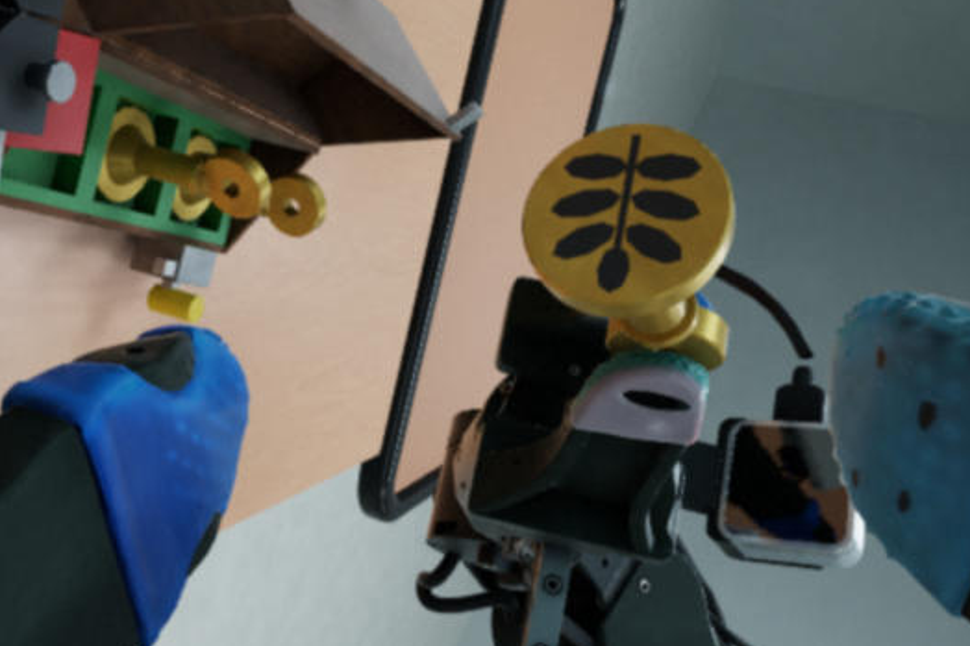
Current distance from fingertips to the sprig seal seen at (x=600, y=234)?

84 mm.

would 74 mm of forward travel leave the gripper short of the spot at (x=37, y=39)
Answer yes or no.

Yes.

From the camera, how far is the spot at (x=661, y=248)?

192 mm.

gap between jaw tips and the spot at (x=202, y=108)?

346 mm.

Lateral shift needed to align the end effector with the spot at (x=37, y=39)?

Left: 115 mm.

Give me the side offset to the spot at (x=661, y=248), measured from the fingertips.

Right: 30 mm.

